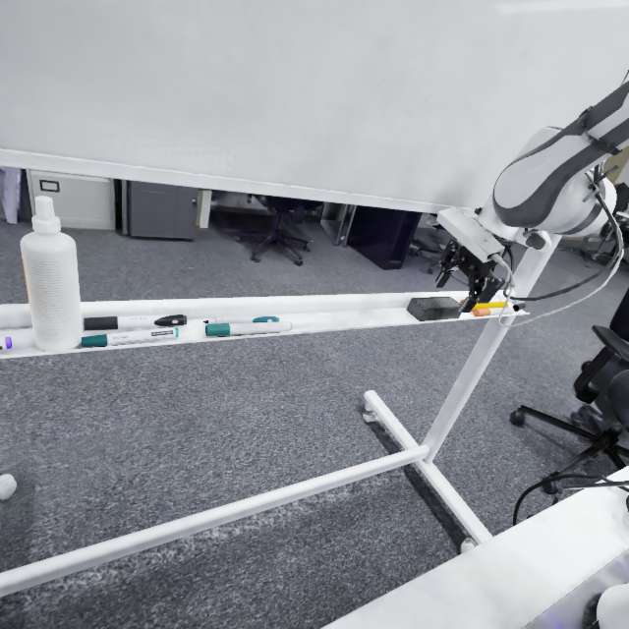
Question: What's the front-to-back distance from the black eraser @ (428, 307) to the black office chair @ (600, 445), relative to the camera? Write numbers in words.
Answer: eight hundred seven millimetres

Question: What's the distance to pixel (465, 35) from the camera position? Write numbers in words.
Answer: five hundred seventy-seven millimetres

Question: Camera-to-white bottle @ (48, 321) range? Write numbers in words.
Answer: four hundred sixty-six millimetres

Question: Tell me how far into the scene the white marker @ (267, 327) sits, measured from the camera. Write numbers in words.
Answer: six hundred twenty-eight millimetres

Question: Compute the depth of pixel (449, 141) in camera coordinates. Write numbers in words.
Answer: six hundred sixty-seven millimetres

